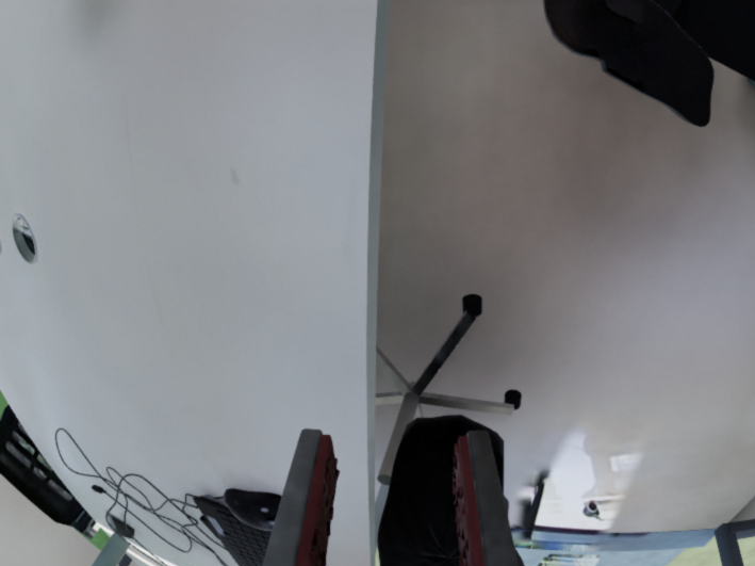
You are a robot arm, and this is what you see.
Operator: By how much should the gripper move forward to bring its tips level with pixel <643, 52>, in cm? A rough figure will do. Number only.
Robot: 25
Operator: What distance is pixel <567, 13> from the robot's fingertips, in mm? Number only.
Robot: 340
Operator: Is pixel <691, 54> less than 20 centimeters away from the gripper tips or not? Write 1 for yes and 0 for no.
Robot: 0
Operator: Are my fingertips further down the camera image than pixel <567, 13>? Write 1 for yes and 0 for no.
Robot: 1
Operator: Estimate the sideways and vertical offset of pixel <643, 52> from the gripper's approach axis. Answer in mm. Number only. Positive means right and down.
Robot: [195, -142]
